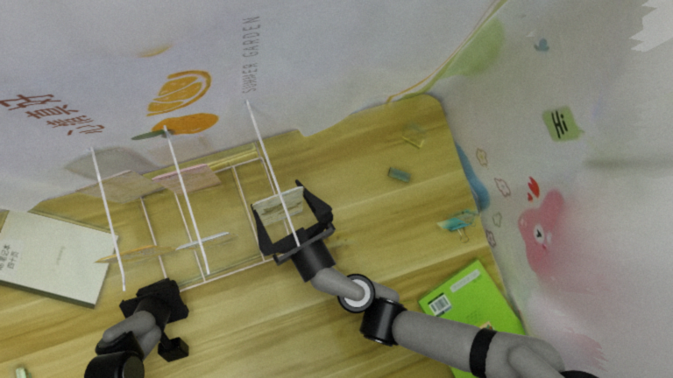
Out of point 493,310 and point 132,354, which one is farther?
point 493,310

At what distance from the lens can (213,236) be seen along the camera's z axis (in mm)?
713

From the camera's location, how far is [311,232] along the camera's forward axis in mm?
771

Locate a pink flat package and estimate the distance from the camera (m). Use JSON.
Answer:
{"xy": [204, 177], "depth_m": 0.816}

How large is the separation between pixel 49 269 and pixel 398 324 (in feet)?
2.19

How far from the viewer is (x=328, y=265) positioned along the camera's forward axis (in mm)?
722

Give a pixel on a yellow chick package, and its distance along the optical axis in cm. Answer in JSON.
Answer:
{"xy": [161, 251], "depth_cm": 81.8}

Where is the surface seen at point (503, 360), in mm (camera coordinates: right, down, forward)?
(204, 209, 590)

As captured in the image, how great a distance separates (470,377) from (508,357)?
0.46m

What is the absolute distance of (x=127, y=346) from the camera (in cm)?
73.5

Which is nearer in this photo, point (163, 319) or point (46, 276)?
point (163, 319)

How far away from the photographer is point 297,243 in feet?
2.27

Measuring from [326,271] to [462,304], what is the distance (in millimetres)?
421

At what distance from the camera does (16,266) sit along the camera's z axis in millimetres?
906

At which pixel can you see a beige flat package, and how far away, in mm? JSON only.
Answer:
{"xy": [132, 181], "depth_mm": 763}

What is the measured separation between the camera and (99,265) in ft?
3.04

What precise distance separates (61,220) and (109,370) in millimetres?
385

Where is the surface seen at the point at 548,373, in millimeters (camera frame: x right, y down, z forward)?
(237, 206, 541)

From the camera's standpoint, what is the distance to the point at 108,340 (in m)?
0.73

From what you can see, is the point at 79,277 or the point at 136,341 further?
the point at 79,277
